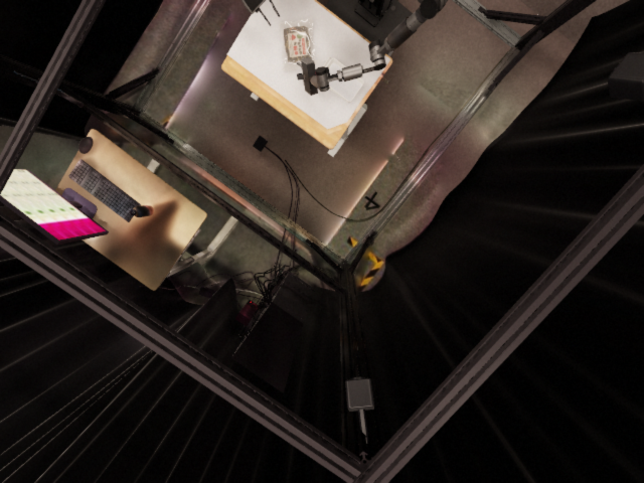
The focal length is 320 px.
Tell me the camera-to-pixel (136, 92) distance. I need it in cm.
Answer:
251
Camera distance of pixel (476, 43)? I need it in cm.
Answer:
234
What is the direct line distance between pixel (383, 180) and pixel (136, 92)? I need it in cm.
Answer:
205
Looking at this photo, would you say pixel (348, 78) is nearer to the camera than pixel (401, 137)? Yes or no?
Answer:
Yes.
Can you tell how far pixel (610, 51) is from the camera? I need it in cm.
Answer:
197
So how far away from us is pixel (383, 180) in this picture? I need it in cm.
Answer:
254
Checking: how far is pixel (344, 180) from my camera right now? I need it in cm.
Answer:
255
